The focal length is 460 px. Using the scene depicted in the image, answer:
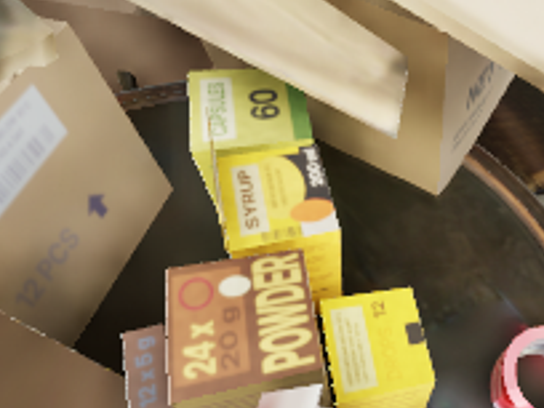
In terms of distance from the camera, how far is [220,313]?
1.063 feet

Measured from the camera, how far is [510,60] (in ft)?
0.63

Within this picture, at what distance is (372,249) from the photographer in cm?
50.7

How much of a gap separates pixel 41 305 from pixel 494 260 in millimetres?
429

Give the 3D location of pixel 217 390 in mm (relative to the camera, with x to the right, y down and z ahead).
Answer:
(-29, 115, 292)

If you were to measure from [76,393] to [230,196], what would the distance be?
167mm

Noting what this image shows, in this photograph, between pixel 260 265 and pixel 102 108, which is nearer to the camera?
pixel 260 265

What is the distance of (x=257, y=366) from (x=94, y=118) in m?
0.29

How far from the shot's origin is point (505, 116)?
1.04 m

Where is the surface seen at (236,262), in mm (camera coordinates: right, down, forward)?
(-19, 44, 347)

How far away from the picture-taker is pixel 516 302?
17.13 inches

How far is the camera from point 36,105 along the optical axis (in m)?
0.44

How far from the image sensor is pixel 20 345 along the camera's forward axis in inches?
11.02

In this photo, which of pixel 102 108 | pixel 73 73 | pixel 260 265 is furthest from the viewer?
pixel 102 108

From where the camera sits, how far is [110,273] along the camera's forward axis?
1.717 ft

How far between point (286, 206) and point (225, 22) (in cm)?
13.0
